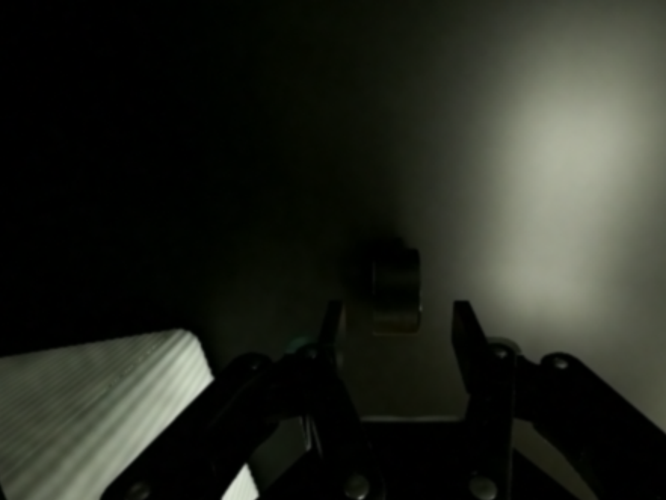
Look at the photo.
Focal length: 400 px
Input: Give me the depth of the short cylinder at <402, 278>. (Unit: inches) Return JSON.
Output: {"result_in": 7.7}
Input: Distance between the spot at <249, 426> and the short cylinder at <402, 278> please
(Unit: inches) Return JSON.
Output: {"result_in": 3.8}
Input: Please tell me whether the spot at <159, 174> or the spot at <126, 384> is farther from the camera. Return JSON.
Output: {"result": "spot at <159, 174>"}
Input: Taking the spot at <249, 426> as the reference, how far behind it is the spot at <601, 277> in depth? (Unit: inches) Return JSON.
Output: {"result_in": 3.5}
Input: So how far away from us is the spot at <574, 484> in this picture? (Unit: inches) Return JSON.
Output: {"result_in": 11.0}
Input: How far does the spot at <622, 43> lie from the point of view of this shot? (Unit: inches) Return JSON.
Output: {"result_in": 7.3}
